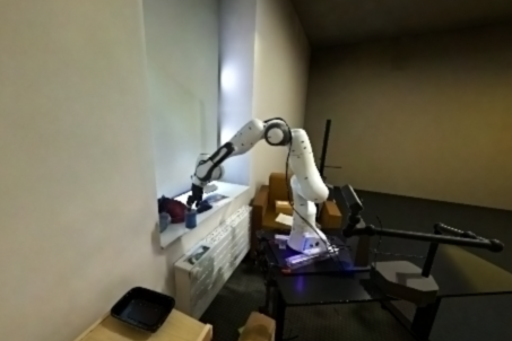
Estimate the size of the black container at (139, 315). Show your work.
Real size ≈ 20.6 cm
Edges: (119, 298), (167, 317)
Size in pixels = sqrt((167 - 119)^2 + (317 - 298)^2) = 52 px
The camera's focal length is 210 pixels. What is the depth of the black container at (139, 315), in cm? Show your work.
Depth = focal length * real size / size in pixels = 210 * 20.6 / 52 = 83.2 cm
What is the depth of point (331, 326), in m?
1.558
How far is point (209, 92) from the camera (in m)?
2.082
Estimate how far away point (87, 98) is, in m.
0.748
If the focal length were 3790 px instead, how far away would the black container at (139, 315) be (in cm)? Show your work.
Depth = focal length * real size / size in pixels = 3790 * 20.6 / 52 = 1501.4 cm
